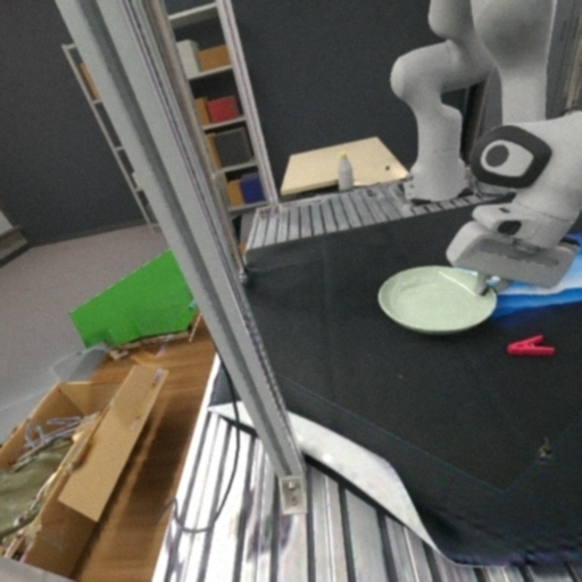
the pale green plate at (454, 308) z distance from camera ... 59.7cm.
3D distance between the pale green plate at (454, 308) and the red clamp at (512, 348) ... 12.7cm.
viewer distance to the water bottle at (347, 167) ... 129.9cm.
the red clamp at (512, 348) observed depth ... 48.6cm.
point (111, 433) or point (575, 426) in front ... Point (575, 426).
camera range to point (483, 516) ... 33.5cm.
